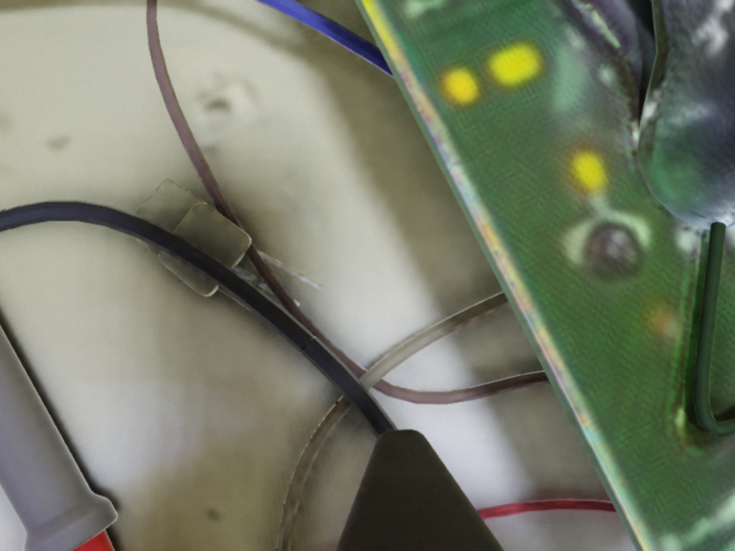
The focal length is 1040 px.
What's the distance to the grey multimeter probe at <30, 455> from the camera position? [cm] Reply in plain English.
Close to 14.3 centimetres.

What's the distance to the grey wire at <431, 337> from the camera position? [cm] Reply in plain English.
Close to 15.2 centimetres.

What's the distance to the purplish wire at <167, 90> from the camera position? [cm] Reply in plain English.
Close to 15.8 centimetres.

